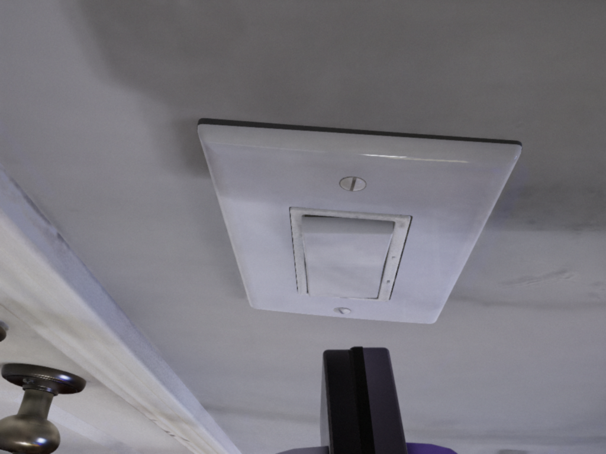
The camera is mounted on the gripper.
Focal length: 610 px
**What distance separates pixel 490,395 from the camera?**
From where the picture was taken, pixel 490,395 is about 36.3 centimetres away.

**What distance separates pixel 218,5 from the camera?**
From where the picture was taken, pixel 218,5 is about 12.0 centimetres away.

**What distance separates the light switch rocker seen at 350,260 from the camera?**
From where the picture was taken, the light switch rocker seen at 350,260 is about 19.6 centimetres away.

